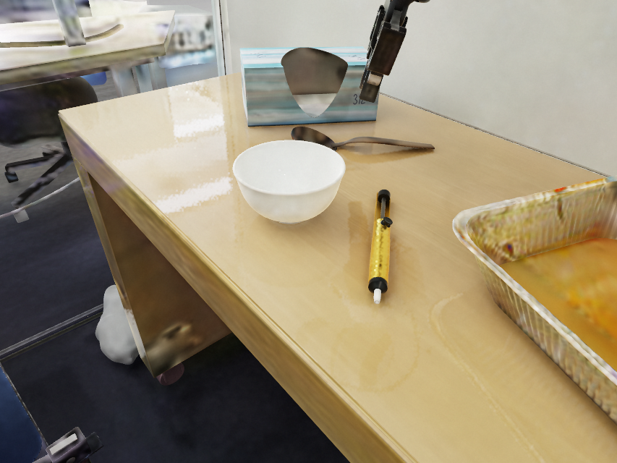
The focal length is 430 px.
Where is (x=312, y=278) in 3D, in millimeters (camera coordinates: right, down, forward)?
(4, 47, 430)

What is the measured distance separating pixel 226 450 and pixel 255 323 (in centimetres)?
83.4

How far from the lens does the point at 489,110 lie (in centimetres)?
74.3

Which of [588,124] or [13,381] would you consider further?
[13,381]

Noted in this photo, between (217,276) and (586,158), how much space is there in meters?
0.58

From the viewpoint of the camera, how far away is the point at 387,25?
47.3cm

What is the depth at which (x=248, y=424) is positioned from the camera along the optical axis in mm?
1143

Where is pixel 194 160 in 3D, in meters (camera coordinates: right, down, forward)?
(-0.166, -0.103, 0.624)

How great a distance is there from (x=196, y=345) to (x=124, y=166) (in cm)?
69.8

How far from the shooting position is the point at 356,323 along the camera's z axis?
1.259ft

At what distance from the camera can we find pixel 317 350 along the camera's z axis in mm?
359

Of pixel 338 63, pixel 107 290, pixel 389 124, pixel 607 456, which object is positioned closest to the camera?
pixel 607 456

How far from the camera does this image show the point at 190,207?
0.53 m

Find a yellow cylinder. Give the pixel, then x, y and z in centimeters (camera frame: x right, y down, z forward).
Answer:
[377, 264], at (6.7, 3.2, 42.0)

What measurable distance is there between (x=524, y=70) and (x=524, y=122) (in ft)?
0.27

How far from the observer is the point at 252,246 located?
1.537 feet

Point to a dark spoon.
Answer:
[305, 132]

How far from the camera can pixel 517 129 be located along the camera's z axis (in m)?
0.72

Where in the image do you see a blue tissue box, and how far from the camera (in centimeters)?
(338,67), 80.5 centimeters

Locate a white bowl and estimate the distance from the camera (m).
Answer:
(291, 194), 0.432 m

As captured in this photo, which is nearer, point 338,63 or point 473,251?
point 473,251
